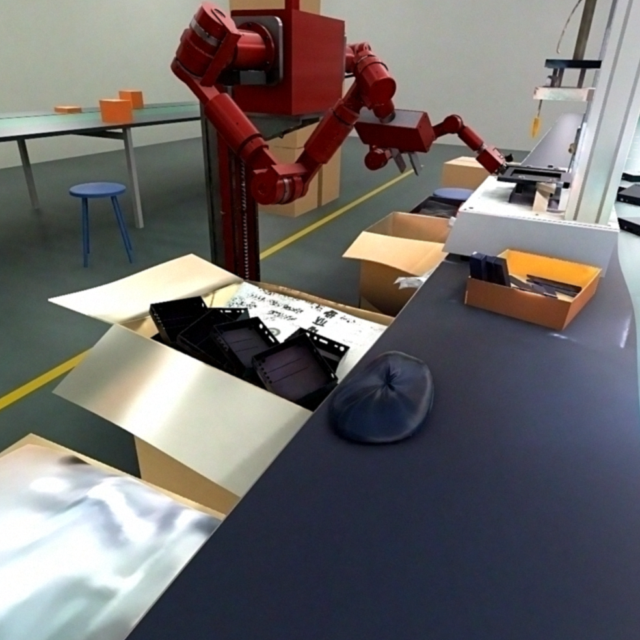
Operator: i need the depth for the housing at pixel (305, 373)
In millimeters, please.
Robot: approx. 864 mm
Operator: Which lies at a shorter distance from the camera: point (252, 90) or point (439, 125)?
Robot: point (252, 90)
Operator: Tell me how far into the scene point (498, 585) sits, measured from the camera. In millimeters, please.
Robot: approx. 426 mm
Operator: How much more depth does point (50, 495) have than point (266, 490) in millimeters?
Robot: approx. 151 mm
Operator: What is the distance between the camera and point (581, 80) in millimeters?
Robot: approx. 1024 mm
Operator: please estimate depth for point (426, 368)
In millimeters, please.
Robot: approx. 702 mm
